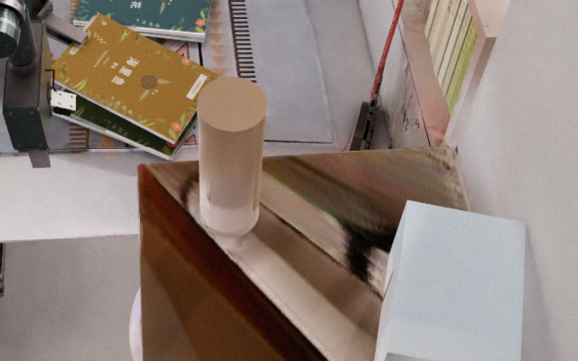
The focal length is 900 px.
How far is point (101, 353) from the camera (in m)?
2.008
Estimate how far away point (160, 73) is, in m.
1.463
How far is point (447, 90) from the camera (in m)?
1.281
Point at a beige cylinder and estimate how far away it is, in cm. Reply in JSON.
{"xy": [228, 143], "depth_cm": 92.7}
